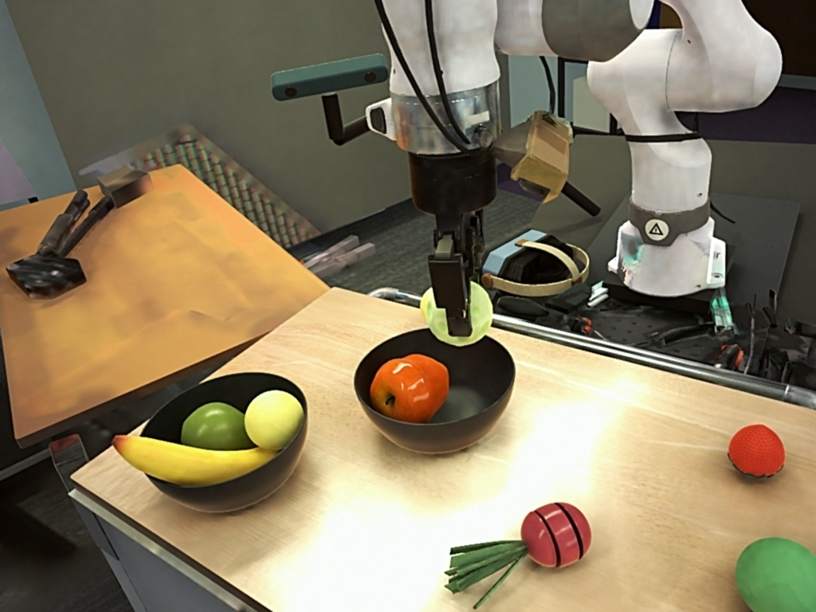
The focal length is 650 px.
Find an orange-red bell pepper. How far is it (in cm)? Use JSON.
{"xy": [408, 399], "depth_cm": 66.2}
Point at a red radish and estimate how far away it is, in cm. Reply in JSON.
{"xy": [570, 541], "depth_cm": 51.6}
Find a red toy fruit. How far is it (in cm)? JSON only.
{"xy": [765, 448], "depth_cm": 57.1}
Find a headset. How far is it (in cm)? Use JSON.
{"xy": [531, 251], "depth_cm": 118.1}
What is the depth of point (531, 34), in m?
0.506
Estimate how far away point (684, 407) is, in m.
0.686
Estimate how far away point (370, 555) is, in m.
0.575
